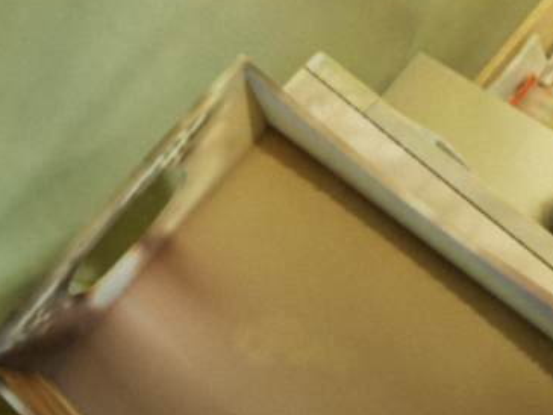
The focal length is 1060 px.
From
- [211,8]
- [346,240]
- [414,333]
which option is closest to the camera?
[414,333]

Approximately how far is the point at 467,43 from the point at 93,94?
0.566m

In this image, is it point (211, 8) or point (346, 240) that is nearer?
point (346, 240)

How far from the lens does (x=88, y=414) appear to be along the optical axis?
92.7cm

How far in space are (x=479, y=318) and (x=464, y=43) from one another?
641 millimetres

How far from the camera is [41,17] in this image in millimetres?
929

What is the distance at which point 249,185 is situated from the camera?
0.955 m

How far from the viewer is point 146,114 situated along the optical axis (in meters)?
1.070

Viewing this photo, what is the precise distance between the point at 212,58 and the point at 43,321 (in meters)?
0.326

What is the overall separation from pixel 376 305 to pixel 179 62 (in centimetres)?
35.3

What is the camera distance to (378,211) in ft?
2.916

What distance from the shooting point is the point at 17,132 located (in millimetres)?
978

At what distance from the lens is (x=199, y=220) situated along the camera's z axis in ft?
3.158

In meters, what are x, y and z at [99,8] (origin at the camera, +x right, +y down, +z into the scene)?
(-0.158, -0.178, 0.964)

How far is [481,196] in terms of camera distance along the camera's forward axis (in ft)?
2.807

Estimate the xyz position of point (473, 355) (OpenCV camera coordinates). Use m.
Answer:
(0.151, 0.113, 0.799)

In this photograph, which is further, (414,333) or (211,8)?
(211,8)
